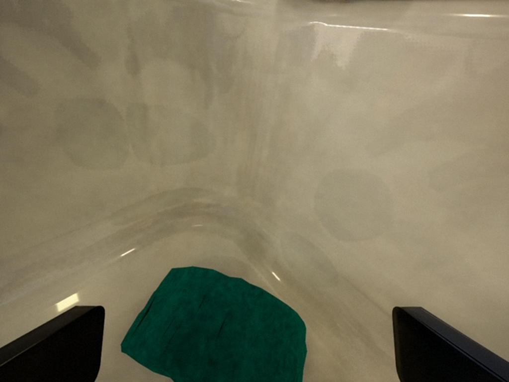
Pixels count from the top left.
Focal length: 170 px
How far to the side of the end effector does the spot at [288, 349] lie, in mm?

Around 18 millimeters to the right.

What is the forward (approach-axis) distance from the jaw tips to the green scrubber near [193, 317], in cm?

Roughly 0.8 centimeters ahead of the tips.

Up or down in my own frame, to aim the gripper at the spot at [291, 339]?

It's down in the gripper's frame.

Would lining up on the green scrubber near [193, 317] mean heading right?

nope

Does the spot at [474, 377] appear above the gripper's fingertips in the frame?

Nope.

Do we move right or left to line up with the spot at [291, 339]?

Right for the spot at [291, 339].

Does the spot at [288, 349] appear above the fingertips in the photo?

Nope.

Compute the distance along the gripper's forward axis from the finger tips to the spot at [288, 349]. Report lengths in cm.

1.5 centimeters from the fingertips.

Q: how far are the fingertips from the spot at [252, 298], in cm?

1.6 centimeters from the fingertips.

